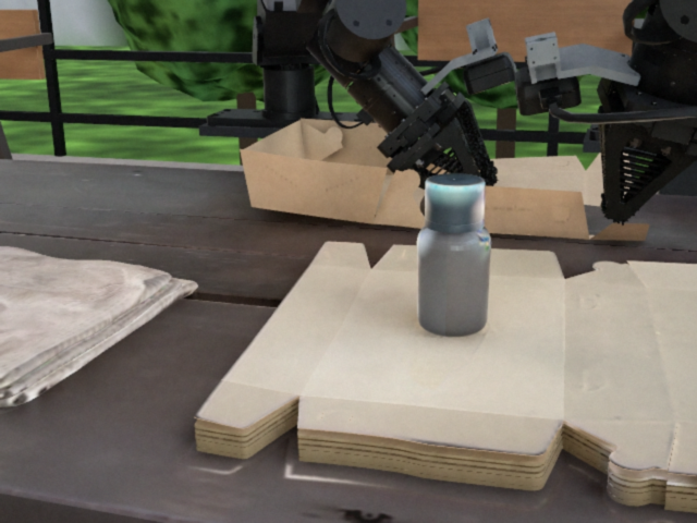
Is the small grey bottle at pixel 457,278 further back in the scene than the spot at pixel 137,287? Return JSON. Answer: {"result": false}
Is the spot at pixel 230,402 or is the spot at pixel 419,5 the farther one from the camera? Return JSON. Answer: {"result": "spot at pixel 419,5"}
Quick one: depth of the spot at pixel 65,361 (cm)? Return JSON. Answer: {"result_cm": 51.7}
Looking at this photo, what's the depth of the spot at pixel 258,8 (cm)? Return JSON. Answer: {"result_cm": 110.9}
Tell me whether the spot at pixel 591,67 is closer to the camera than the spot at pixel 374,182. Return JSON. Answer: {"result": true}
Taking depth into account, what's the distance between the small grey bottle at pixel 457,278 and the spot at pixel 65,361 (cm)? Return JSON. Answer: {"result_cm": 21.8}
